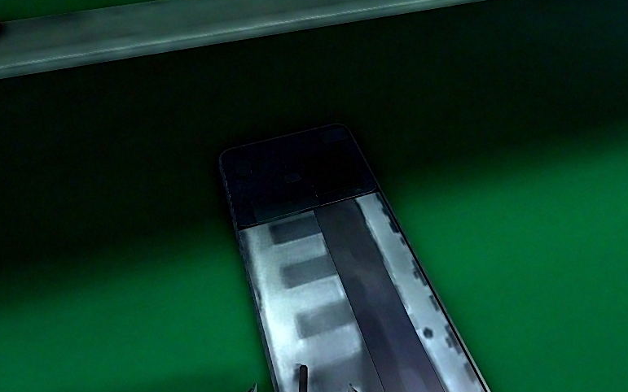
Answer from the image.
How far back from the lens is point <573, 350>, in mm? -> 138
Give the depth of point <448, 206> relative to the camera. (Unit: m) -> 0.169
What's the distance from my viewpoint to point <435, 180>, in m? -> 0.177
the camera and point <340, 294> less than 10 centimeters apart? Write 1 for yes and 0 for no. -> 0
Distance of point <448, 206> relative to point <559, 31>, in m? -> 0.188
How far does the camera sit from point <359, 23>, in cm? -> 24.6
